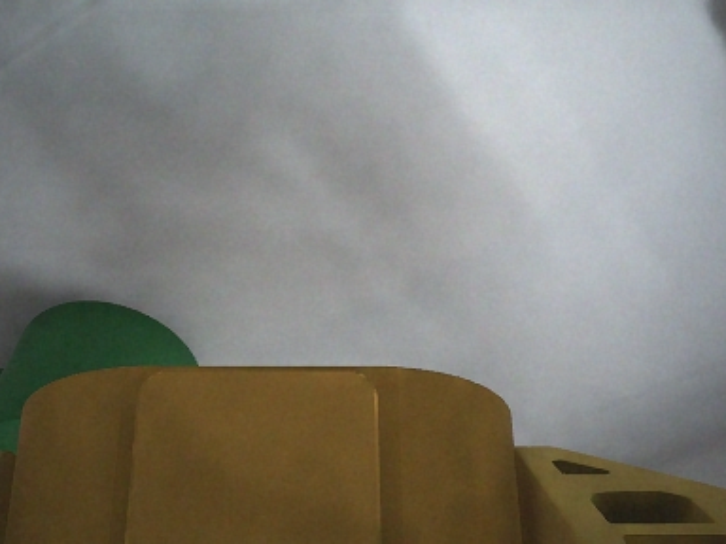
Between the point at (322, 276) and the point at (439, 458), the greater distance from the camera belongs to the point at (322, 276).
For the point at (445, 212) versus the point at (135, 401), closer to the camera is the point at (135, 401).
Of the pair the point at (628, 382) and the point at (154, 467), the one farther out is the point at (628, 382).
The depth at the point at (613, 242) is 19 centimeters.
